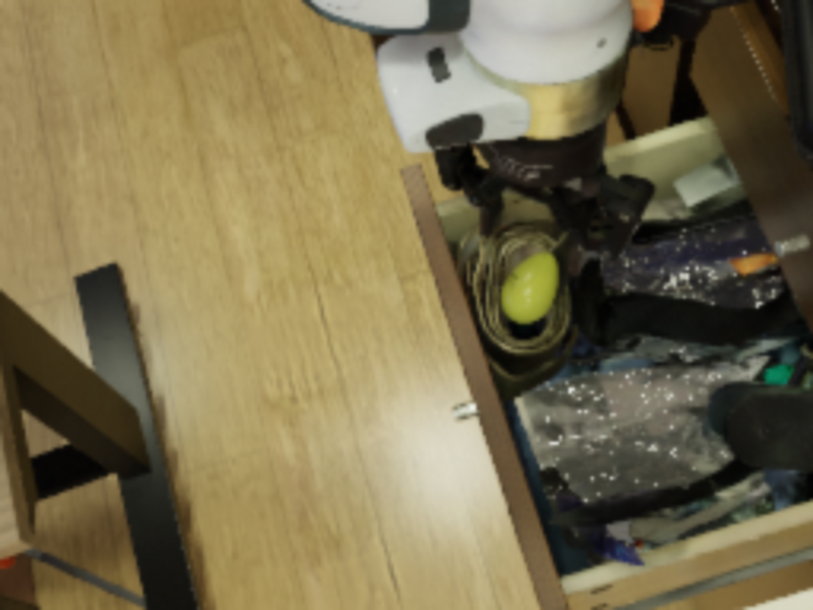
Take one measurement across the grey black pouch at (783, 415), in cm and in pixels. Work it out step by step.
Physical size ≈ 5.7 cm
Edge pixels: (780, 469), (786, 384)
Size in pixels = √((786 - 780)² + (469 - 384)²) = 85 px
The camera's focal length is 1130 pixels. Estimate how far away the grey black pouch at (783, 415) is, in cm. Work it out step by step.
Distance from the camera = focal length × physical size / size in pixels = 1130 × 5.7 / 85 = 75.8 cm
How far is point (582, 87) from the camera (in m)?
0.56
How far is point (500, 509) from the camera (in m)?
1.69
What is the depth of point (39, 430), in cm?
185.3
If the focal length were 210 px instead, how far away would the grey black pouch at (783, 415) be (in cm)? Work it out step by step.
Distance from the camera = focal length × physical size / size in pixels = 210 × 5.7 / 85 = 14.1 cm
